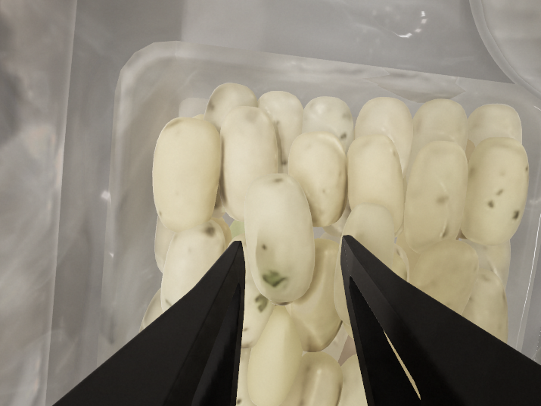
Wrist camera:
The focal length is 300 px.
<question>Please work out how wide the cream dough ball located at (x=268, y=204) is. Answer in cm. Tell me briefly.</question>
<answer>I'd say 3.0cm.</answer>
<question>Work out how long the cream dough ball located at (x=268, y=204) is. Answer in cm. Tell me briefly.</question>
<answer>Roughly 5.6cm.</answer>
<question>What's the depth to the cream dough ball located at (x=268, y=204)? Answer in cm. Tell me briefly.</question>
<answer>Depth: 12.2cm.</answer>
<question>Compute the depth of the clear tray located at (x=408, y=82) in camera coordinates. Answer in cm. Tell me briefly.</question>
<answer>About 17.0cm from the camera.</answer>
